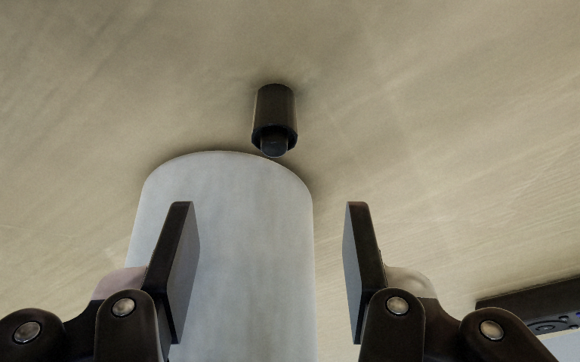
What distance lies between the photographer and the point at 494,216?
0.256 meters

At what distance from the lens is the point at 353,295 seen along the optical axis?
0.118 meters

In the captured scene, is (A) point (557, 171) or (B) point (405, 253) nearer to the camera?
(A) point (557, 171)

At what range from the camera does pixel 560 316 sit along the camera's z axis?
32.0cm

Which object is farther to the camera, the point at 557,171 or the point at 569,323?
the point at 569,323

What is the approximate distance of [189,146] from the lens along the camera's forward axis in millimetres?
204

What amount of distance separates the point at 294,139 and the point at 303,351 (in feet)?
0.271

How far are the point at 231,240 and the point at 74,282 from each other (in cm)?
22.1

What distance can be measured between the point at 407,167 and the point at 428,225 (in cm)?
6.3

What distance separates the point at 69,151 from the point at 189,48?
0.090m

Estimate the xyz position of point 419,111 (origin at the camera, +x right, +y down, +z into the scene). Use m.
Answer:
(0.055, -0.029, 0.185)

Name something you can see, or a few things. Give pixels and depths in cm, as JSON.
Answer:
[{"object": "black marker cap", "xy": [268, 114], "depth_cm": 16.1}]

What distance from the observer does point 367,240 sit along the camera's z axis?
0.117 metres

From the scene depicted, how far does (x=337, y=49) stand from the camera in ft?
0.521

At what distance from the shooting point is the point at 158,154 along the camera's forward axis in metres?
0.209

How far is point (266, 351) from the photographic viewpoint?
157 millimetres

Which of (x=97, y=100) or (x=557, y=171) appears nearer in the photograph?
(x=97, y=100)

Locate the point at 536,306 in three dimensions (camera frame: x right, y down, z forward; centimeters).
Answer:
(18.5, 9.5, 32.9)
